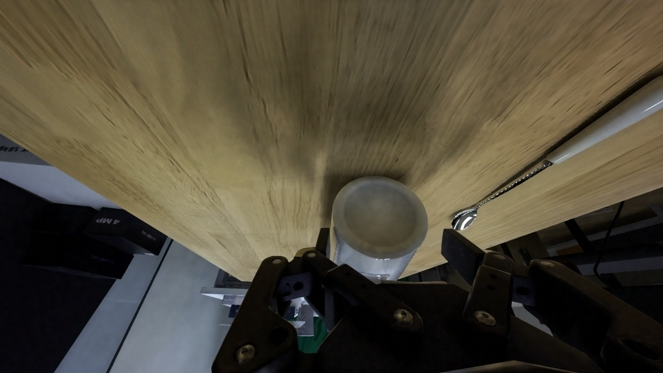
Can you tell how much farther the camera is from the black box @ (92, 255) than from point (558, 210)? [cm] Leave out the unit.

34.7

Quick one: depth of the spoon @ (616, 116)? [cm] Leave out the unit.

10.4

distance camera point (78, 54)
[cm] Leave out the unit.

9.1

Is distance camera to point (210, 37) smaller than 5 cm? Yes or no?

no

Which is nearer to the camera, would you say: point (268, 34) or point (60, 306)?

point (268, 34)

